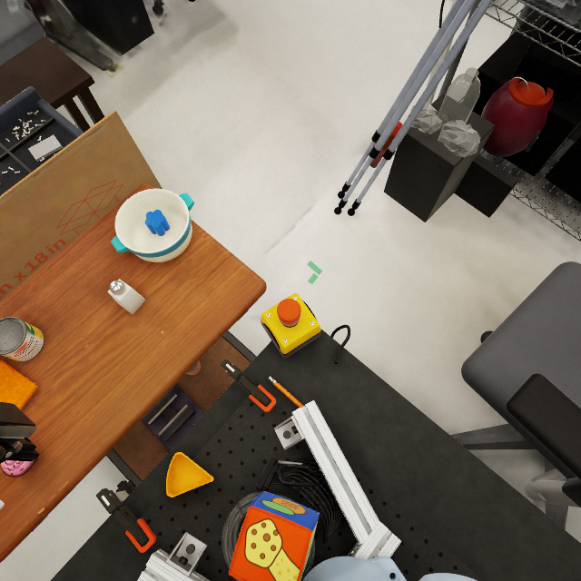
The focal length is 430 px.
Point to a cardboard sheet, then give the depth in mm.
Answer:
[77, 172], 742 mm

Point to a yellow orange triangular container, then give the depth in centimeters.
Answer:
(180, 477), 67.2 centimeters

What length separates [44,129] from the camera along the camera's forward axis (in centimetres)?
105.5

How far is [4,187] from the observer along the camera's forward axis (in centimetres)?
99.7

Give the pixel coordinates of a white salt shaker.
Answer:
(120, 288)

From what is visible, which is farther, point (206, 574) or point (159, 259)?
point (159, 259)

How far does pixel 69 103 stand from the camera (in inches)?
63.41

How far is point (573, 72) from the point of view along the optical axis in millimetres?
1280

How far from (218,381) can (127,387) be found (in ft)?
2.194

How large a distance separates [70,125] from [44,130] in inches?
2.74

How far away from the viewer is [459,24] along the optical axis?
110.1cm

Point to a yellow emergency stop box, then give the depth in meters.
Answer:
(300, 330), 0.715 meters

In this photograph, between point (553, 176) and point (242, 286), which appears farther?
point (553, 176)

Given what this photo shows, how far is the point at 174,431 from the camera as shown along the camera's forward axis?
1283 mm

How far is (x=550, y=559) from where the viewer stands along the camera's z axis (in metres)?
0.637

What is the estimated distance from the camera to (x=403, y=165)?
60.28 inches

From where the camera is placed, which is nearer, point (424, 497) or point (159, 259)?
point (424, 497)

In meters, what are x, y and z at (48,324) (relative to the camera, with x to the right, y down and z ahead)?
(-0.431, 0.061, 0.769)

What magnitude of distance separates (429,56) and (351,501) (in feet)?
3.882

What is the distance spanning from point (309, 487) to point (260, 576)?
0.482ft

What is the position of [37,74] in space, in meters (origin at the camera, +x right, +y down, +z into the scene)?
(-0.758, -0.646, 1.292)

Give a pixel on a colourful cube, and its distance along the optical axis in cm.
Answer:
[290,526], 53.2 cm
